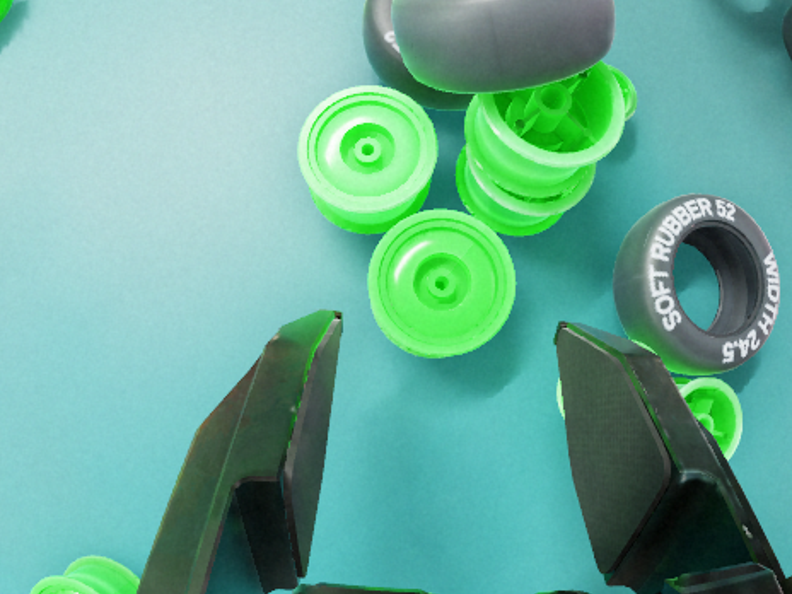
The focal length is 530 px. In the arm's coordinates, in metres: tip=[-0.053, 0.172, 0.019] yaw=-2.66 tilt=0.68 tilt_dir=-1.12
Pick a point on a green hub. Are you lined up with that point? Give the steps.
Green hub: pixel (429, 258)
Going straight down, the gripper lands at: (450, 330)
Offset right in the picture: about -0.005 m
Offset up in the picture: about 0.016 m
Picture right, in the arm's axes = (cos(yaw), sin(yaw)) = (cos(-2.66), sin(-2.66)) = (-0.886, -0.463)
Picture up, in the arm's axes = (-sin(yaw), cos(yaw)) = (0.463, -0.886)
Move = offset right * picture right + offset up * picture up = -0.005 * (-0.886, -0.463) + 0.016 * (0.463, -0.886) = (0.012, -0.012) m
Goal = tip + move = (-0.053, 0.172) + (0.012, -0.012) = (-0.041, 0.160) m
Distance to move = sqrt(0.012^2 + (-0.012)^2) = 0.017 m
Lined up (within 0.02 m)? 0.017 < 0.02, so yes
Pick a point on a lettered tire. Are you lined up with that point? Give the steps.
Lettered tire: pixel (731, 262)
Going straight down, the gripper lands at: (450, 330)
Offset right in the picture: about 0.089 m
Offset up in the picture: about 0.025 m
Picture right, in the arm's axes = (cos(yaw), sin(yaw)) = (cos(-2.66), sin(-2.66)) = (-0.886, -0.463)
Picture up, in the arm's axes = (-sin(yaw), cos(yaw)) = (0.463, -0.886)
Move = offset right * picture right + offset up * picture up = 0.089 * (-0.886, -0.463) + 0.025 * (0.463, -0.886) = (-0.067, -0.063) m
Goal = tip + move = (-0.053, 0.172) + (-0.067, -0.063) = (-0.120, 0.109) m
Distance to move = sqrt((-0.067)^2 + (-0.063)^2) = 0.092 m
Lined up (within 0.02 m)? 0.092 >= 0.02, so no
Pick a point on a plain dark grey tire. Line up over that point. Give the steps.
Plain dark grey tire: pixel (521, 5)
Going straight down, the gripper lands at: (450, 330)
Offset right in the picture: about 0.005 m
Offset up in the picture: about 0.054 m
Picture right, in the arm's axes = (cos(yaw), sin(yaw)) = (cos(-2.66), sin(-2.66)) = (-0.886, -0.463)
Picture up, in the arm's axes = (-sin(yaw), cos(yaw)) = (0.463, -0.886)
Move = offset right * picture right + offset up * picture up = 0.005 * (-0.886, -0.463) + 0.054 * (0.463, -0.886) = (0.021, -0.050) m
Goal = tip + move = (-0.053, 0.172) + (0.021, -0.050) = (-0.032, 0.122) m
Distance to move = sqrt(0.021^2 + (-0.050)^2) = 0.054 m
Lined up already (within 0.02 m)? 0.054 >= 0.02, so no
